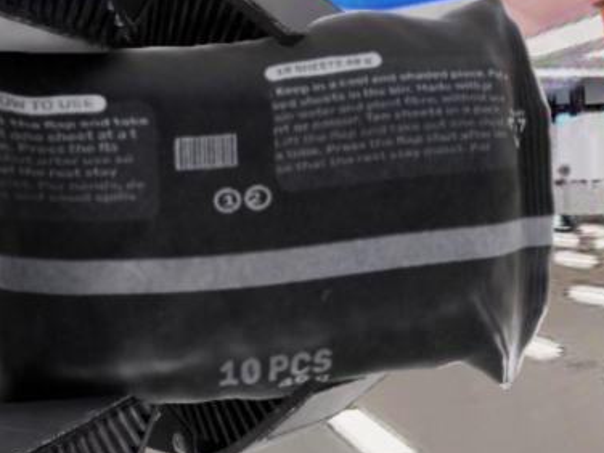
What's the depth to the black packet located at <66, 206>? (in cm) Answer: 17.0 centimeters
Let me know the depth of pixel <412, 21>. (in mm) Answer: 185 millimeters
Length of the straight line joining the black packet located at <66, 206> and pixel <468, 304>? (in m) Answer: 0.077 meters
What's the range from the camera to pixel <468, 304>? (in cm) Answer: 18.0 centimeters
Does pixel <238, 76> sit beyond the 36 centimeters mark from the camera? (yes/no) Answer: No
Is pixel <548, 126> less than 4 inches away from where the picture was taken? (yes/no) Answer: No
